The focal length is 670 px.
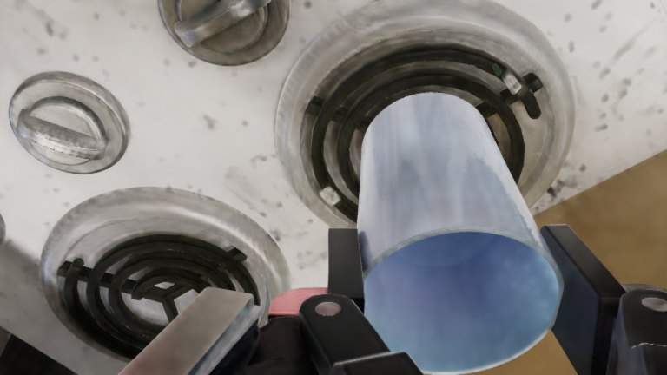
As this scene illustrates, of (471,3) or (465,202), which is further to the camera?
(471,3)

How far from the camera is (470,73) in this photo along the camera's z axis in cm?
28.5

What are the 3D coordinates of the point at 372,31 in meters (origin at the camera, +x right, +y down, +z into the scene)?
(0.015, -0.062, 0.267)

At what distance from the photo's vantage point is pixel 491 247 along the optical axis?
18.6 centimetres

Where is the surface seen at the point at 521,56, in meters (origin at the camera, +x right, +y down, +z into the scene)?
(0.076, -0.053, 0.273)

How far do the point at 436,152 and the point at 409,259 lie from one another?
0.041m

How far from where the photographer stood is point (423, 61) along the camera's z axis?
0.923ft

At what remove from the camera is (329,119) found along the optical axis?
0.937 ft

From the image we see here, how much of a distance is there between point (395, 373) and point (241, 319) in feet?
0.099

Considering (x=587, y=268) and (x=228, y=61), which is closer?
(x=587, y=268)

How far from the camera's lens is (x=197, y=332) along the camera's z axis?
4.15 inches

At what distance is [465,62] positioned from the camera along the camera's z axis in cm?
26.9

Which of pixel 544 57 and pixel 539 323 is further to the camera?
pixel 544 57

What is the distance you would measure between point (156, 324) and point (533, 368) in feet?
0.689

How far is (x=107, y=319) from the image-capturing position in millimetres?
366

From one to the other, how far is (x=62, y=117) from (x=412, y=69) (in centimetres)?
15.2

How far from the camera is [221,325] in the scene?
10.7 centimetres
